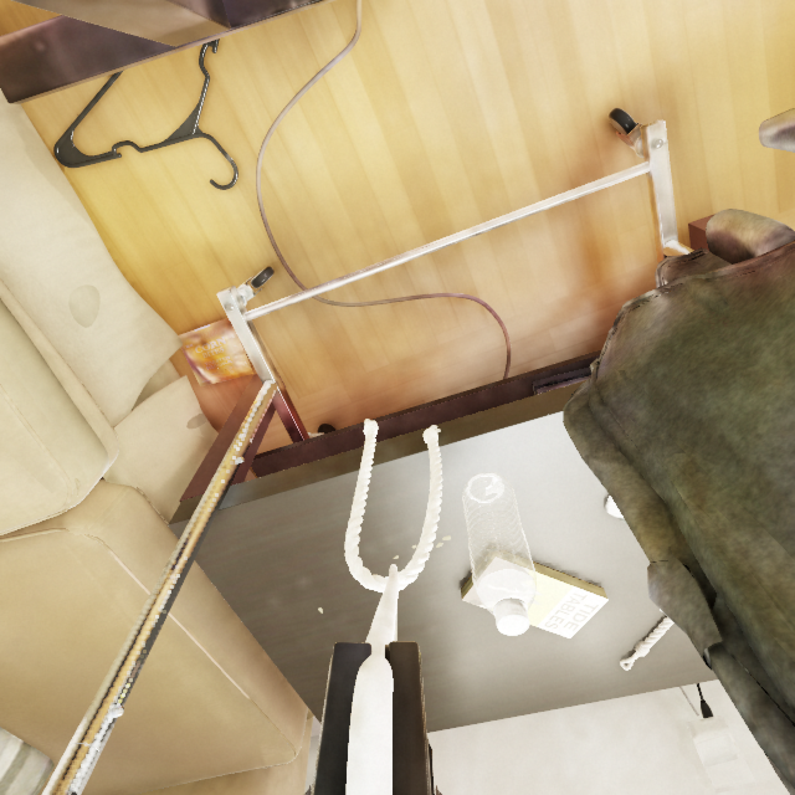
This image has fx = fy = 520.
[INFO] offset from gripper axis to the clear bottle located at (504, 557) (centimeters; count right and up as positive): (10.7, -24.3)
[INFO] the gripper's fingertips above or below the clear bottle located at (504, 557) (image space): below
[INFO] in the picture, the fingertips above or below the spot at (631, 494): below
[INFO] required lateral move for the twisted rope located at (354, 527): left
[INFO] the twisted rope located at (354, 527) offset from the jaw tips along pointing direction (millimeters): 316
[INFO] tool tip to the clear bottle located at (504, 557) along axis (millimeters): 337
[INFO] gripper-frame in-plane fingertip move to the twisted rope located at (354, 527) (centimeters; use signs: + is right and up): (-3.5, -19.4)
